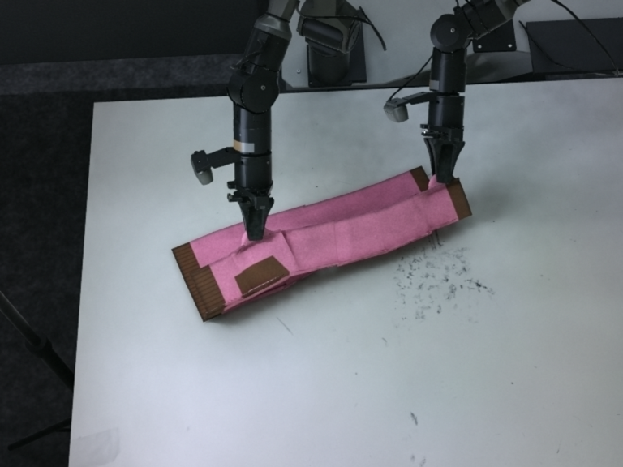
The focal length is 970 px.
1. Depth estimate for the trousers at (x=376, y=229), please. Give it in metres. No need to be exact. Just the number.
1.6
2. Distance between the point at (x=242, y=465) and the trousers at (x=376, y=229) please
Give it in metres. No need to be exact. Just the number.
0.4
3. How far off is the point at (x=315, y=408) from whoever took this picture in metres? No need to be exact. Just the number.
1.5
4. Taking 0.83 metres as the threshold, is the point at (x=470, y=259) beyond it from the camera?
yep
5. what is distance between the point at (x=470, y=259) and the point at (x=488, y=70)
Give it in metres. No need to be exact. Just the number.
0.5
6. what is distance of the point at (x=546, y=174) to the camera
Give it in metres. No need to be exact. Just the number.
1.7
